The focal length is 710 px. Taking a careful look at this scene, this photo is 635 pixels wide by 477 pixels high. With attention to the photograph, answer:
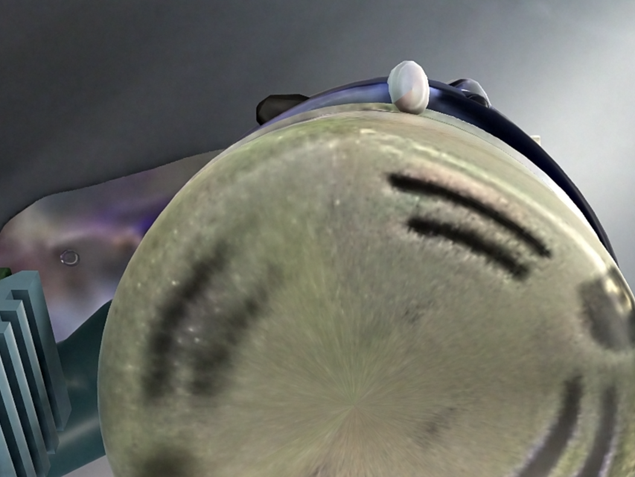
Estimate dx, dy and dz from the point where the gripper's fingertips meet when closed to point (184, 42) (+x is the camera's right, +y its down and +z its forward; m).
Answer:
(-0.058, -0.089, 0.173)

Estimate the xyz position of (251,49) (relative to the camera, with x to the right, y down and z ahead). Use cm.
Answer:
(-2.6, -7.5, 27.8)

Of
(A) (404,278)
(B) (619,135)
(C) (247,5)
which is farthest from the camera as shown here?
(B) (619,135)

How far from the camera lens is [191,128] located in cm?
26.6

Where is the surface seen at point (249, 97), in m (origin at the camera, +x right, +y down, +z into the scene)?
(-0.027, -0.055, 0.277)

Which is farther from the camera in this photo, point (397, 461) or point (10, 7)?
point (10, 7)

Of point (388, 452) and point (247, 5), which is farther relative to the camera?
point (247, 5)

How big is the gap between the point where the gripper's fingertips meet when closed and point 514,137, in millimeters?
36

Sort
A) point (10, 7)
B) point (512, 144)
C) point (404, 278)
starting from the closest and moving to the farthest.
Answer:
point (404, 278) < point (512, 144) < point (10, 7)

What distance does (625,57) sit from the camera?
14.53 inches

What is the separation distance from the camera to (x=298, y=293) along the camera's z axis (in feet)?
0.262

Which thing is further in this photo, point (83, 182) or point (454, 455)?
point (83, 182)

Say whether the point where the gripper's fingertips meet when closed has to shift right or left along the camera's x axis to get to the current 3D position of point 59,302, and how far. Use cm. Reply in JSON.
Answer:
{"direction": "left", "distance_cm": 9.4}

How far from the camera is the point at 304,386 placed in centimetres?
8.2

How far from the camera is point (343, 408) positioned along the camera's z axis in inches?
3.24

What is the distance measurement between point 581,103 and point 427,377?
12.18 inches

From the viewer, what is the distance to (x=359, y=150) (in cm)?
7.9

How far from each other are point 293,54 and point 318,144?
216 mm

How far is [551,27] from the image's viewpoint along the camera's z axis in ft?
1.141

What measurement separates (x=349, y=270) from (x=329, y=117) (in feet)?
0.068

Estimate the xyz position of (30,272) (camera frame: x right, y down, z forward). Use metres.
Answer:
(-0.036, 0.004, 0.086)

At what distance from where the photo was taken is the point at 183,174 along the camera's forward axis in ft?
0.853

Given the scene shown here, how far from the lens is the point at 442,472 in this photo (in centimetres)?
8.3

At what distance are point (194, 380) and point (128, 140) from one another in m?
0.189

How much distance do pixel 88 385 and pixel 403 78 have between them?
8.5 cm
